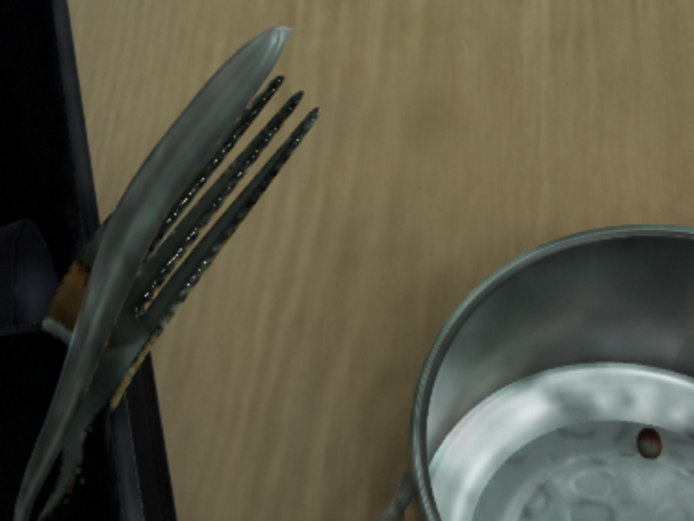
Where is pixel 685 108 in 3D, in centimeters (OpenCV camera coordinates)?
(9.9, -4.4, 46.3)

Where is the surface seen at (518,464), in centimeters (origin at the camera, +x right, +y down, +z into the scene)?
(4.2, 5.0, 38.6)

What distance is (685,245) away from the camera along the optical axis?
364 mm

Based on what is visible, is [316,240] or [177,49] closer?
[316,240]

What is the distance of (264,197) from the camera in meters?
0.429

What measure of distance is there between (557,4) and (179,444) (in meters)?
0.191

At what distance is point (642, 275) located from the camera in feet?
1.225

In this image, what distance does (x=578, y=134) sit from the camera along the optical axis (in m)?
0.453

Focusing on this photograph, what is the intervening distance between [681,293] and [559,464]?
51 mm

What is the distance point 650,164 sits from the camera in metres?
0.449

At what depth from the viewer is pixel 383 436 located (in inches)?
15.29

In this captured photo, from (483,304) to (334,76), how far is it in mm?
130

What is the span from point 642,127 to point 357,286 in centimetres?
10.4

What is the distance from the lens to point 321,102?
0.451m

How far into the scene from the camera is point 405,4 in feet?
1.564

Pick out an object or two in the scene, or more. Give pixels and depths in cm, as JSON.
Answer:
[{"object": "fork", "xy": [123, 343], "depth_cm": 25.0}, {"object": "metal utensil", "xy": [197, 132], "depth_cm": 21.5}]
